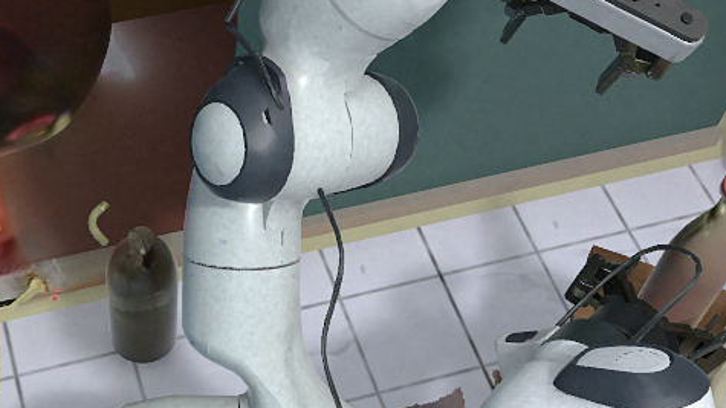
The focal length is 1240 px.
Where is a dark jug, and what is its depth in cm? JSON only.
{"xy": [145, 294], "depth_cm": 149.6}
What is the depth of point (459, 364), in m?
1.657
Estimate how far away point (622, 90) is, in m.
1.666
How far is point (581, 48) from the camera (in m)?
1.558
